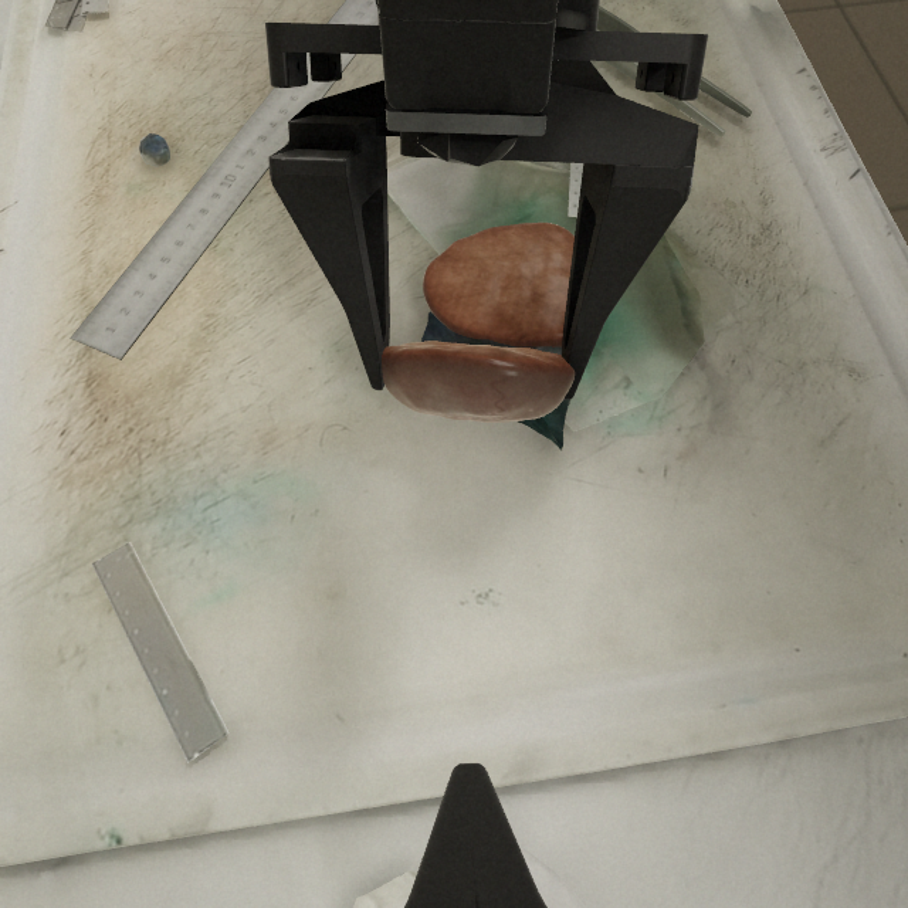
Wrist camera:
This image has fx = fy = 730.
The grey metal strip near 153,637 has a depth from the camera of 24.5 centimeters.
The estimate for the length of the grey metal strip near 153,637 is 7.7 centimeters.
